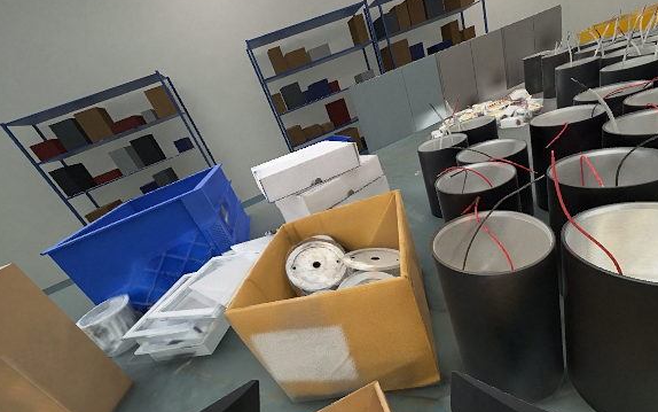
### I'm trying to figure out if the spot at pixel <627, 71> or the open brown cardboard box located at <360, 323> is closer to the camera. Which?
The open brown cardboard box located at <360, 323>

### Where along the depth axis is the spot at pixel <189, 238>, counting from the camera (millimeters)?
673 millimeters

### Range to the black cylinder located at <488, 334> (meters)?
0.221 meters

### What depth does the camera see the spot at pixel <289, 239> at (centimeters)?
45.6 centimeters

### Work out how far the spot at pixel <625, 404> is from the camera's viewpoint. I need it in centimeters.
19.0 centimeters

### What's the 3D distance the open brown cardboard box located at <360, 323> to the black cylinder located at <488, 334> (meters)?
0.111 meters

